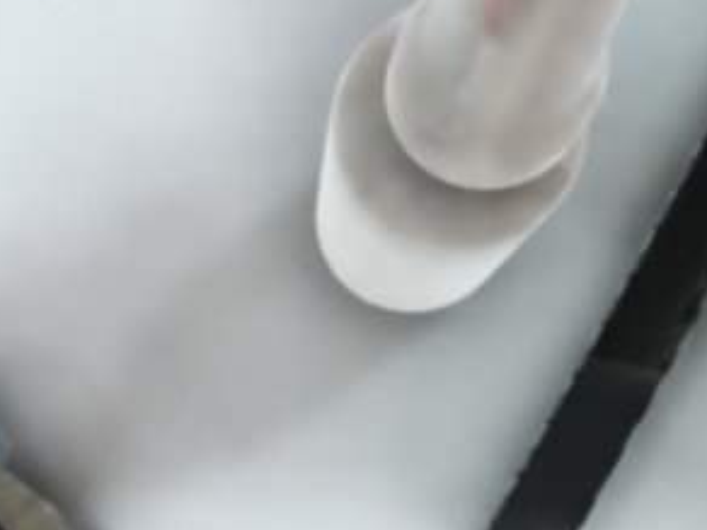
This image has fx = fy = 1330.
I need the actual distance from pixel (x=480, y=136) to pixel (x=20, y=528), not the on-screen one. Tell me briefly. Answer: About 3.5 inches apart.
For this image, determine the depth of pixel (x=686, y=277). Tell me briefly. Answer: Close to 7.2 inches.
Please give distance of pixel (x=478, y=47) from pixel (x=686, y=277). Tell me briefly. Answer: approx 3.5 inches
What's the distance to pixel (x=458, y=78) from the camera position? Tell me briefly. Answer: About 4.4 inches from the camera.
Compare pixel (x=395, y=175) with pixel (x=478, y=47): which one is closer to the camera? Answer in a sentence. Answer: The nearer one is pixel (x=478, y=47).
